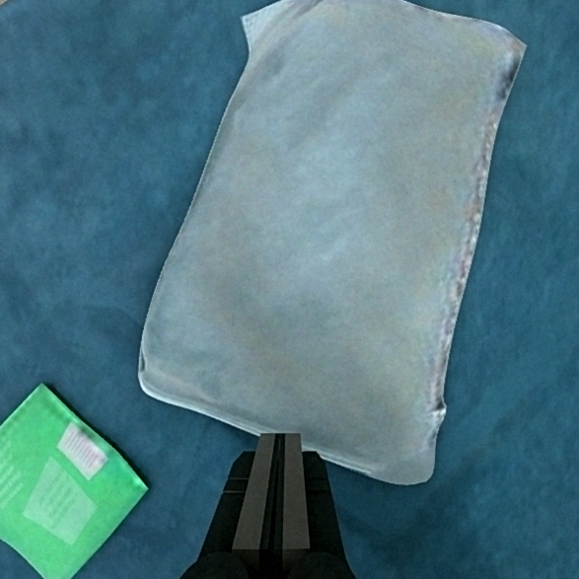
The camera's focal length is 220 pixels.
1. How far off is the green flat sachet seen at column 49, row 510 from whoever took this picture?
0.145m
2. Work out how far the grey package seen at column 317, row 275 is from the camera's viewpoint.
0.127m
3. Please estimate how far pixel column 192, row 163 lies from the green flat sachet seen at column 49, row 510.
0.244m
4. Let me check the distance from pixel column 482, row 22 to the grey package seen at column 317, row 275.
0.191m
